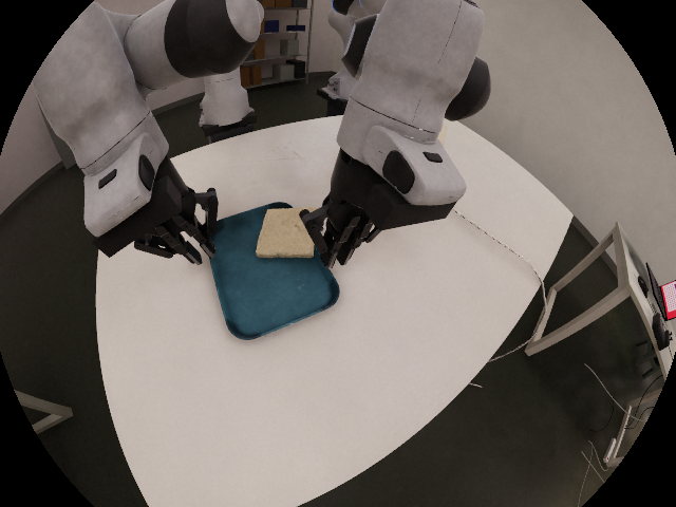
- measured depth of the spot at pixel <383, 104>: 15.4 centimetres
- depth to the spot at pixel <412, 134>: 16.5 centimetres
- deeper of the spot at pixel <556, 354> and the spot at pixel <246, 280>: The spot at pixel <556, 354>
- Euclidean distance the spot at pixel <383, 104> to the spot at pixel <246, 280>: 30.6 centimetres
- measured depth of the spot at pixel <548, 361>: 101.9 centimetres
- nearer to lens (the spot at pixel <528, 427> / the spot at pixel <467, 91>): The spot at pixel <467, 91>
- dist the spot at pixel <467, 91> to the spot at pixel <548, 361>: 169.6 centimetres
